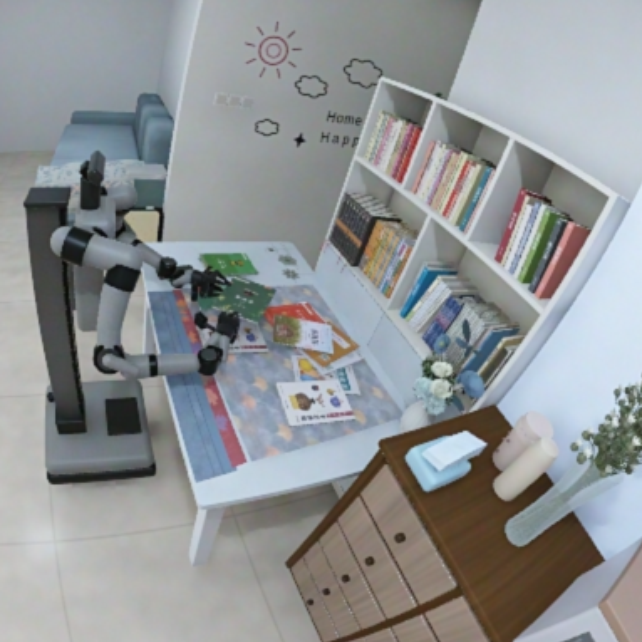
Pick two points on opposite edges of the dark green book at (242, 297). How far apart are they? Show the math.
Actual size ≈ 16.4 cm
Edges: (223, 290), (266, 306)
Apparent size = √((266 − 223)² + (306 − 290)²) = 46 px
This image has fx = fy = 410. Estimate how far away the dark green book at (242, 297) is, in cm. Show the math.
Depth = focal length × actual size / apparent size = 410 × 16.4 / 46 = 146.2 cm
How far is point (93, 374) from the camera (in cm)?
205.0
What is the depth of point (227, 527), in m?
1.601
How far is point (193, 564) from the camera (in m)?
1.396
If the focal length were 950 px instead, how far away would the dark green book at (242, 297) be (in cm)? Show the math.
Depth = focal length × actual size / apparent size = 950 × 16.4 / 46 = 338.7 cm
